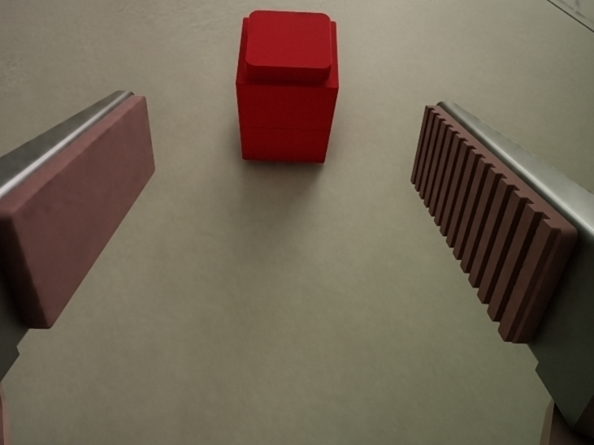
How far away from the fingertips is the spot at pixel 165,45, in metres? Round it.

Around 0.12 m to the spot at pixel 165,45.

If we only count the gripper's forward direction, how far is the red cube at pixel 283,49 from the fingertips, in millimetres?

About 33 mm along the axis.

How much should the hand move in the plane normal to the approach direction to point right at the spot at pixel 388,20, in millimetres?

Go 49 mm right and 15 mm up.

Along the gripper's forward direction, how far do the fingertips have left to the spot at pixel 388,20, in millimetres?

119 mm.

